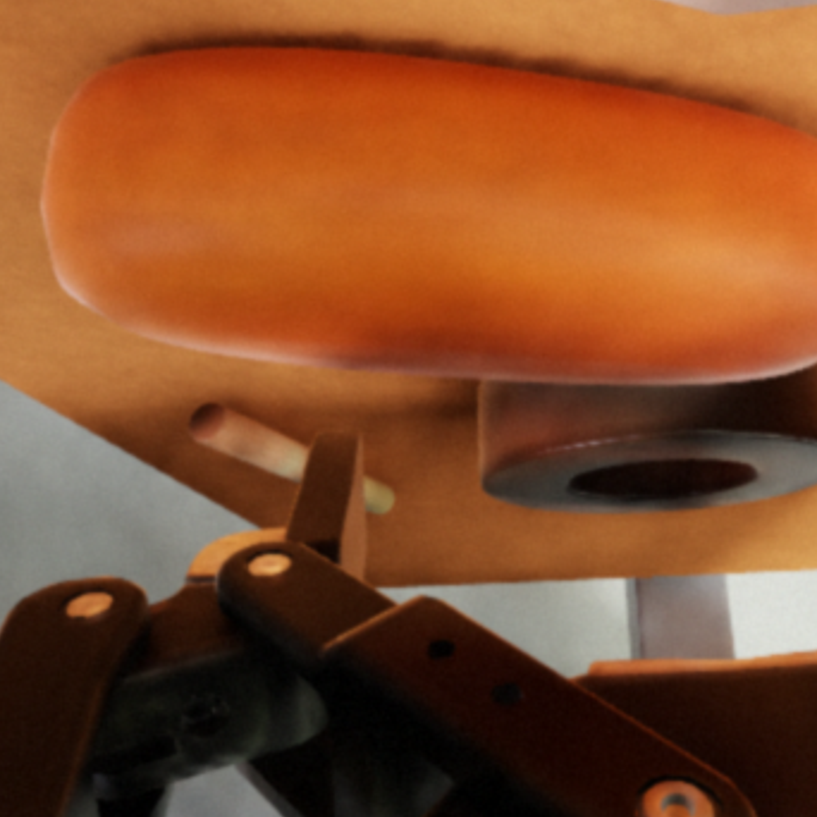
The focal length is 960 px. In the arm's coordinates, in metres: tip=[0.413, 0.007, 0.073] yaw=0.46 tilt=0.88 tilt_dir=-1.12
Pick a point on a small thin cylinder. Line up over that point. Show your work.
Small thin cylinder: pixel (273, 447)
Going straight down, the gripper lands at: (602, 375)
Offset right in the picture: about -0.065 m
Offset up in the picture: about -0.029 m
Picture right, in the arm's axes = (cos(yaw), sin(yaw)) = (cos(0.46), sin(0.46)) = (0.896, 0.444)
Picture up, in the arm's axes = (-sin(yaw), cos(yaw)) = (-0.444, 0.896)
Move = offset right * picture right + offset up * picture up = -0.065 * (0.896, 0.444) + (-0.029) * (-0.444, 0.896) = (-0.045, -0.055) m
Goal = tip + move = (0.413, 0.007) + (-0.045, -0.055) = (0.368, -0.048) m
Length of the move = sqrt((-0.045)^2 + (-0.055)^2) = 0.071 m
Lined up already (within 0.02 m)? 0.071 >= 0.02, so no
